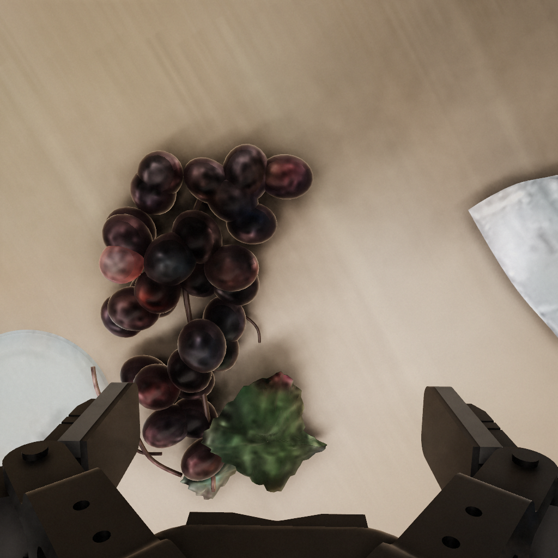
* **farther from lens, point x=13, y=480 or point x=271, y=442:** point x=271, y=442
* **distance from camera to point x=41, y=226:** 0.224 m
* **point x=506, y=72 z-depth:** 0.211 m
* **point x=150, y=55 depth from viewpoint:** 0.211 m
